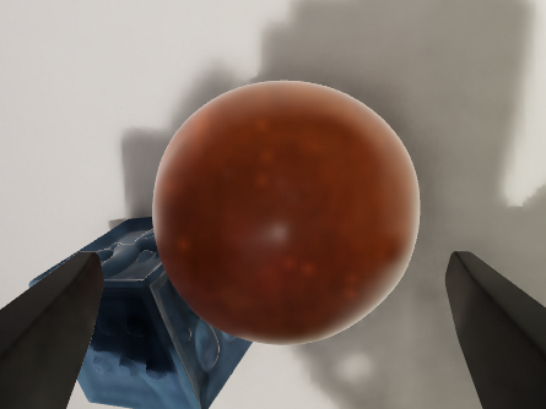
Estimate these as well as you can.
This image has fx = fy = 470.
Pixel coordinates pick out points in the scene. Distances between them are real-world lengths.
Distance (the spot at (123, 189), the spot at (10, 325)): 12.0 cm
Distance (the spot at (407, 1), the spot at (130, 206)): 13.7 cm
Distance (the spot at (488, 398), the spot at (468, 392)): 8.6 cm
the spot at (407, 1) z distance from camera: 13.1 cm
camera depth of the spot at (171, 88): 17.4 cm
